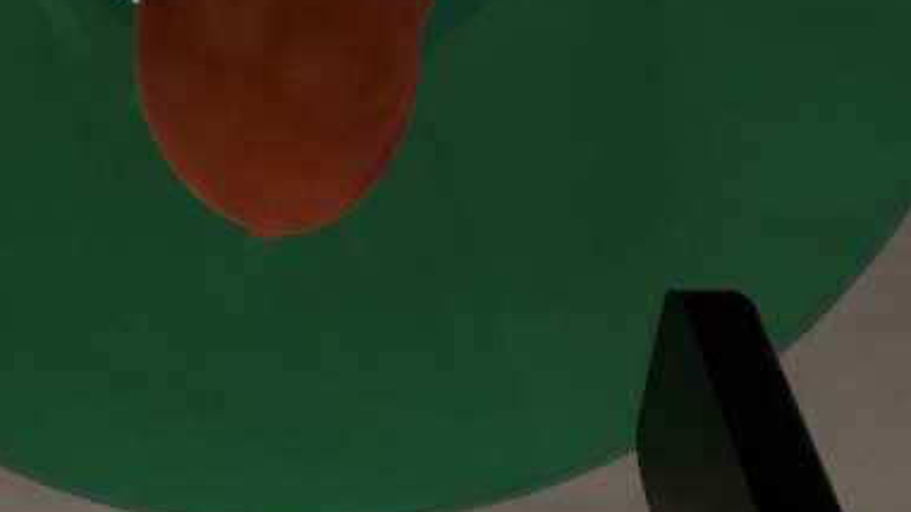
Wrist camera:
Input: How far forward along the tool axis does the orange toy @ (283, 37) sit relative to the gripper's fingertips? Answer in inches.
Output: Roughly 1.7 in.
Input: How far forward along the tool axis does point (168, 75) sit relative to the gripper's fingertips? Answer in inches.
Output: Roughly 1.8 in.
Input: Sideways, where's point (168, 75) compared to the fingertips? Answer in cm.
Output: Left 1.6 cm.
